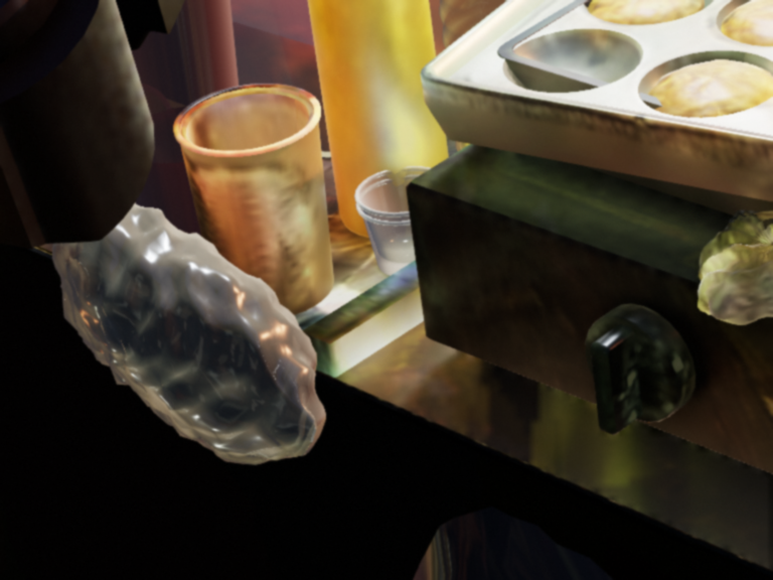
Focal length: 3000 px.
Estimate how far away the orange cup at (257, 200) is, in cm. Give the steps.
Actual size ≈ 6.5 cm
Edges: (194, 205), (325, 195)
Size in pixels = √((325 − 194)² + (205 − 195)²) = 131 px
Depth = focal length × actual size ÷ size in pixels = 3000 × 6.5 ÷ 131 = 148.9 cm
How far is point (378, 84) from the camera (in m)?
1.493
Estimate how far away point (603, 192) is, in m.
1.352
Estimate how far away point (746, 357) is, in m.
1.271
